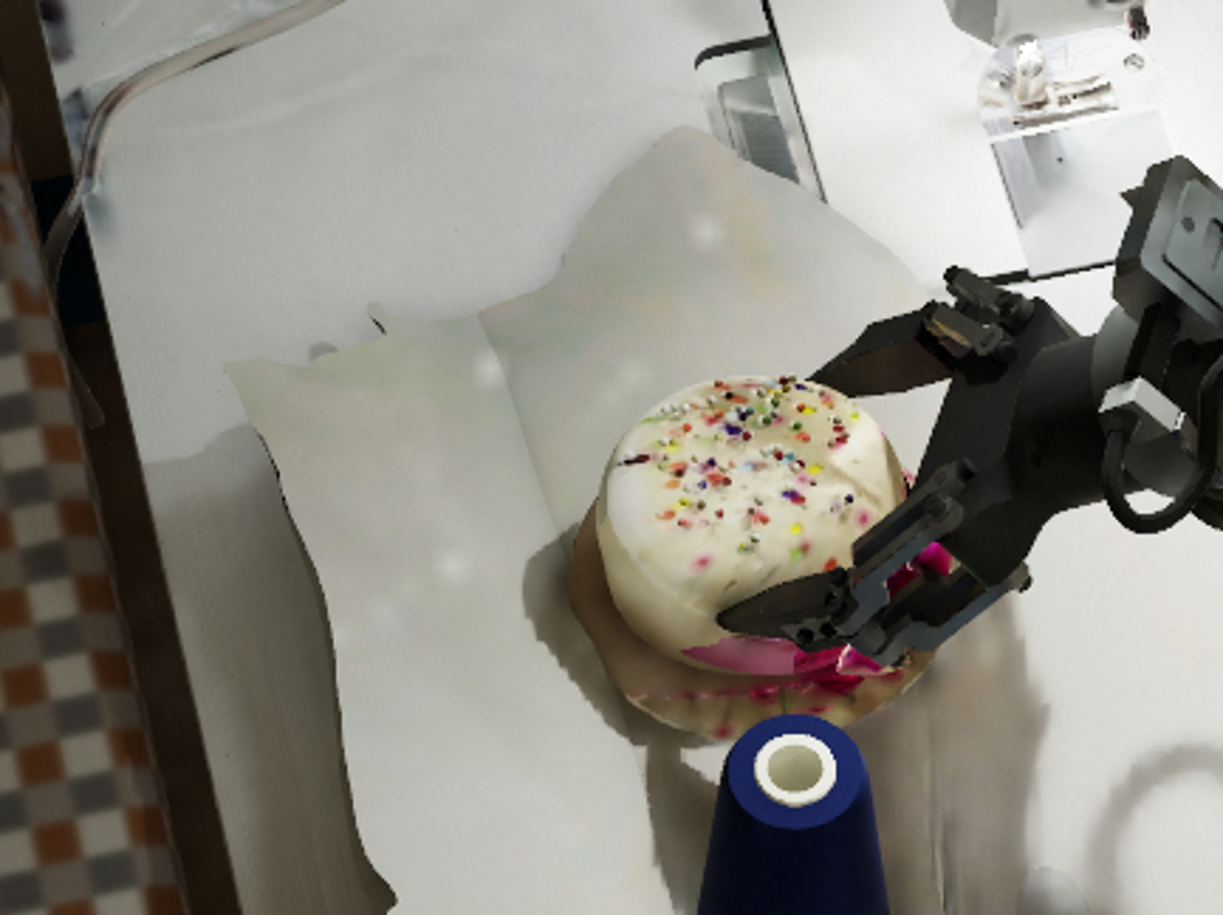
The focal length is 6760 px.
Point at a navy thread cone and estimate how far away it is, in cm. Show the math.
Location: (789, 845)
Edges: (704, 869), (884, 869)
Apparent size = 884 − 704 = 180 px
Actual size ≈ 5.4 cm
Depth = focal length × actual size ÷ apparent size = 6760 × 5.4 ÷ 180 = 202.8 cm
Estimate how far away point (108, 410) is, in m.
3.141
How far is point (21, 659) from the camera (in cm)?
218.7
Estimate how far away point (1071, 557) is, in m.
2.151
